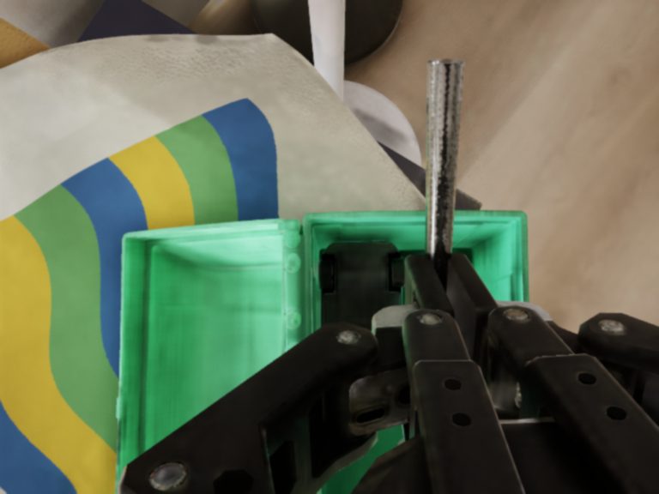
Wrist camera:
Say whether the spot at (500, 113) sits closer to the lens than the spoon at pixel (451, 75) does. No
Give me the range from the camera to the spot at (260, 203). 26.0 cm
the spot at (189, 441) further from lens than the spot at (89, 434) No
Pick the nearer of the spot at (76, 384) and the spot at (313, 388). The spot at (313, 388)
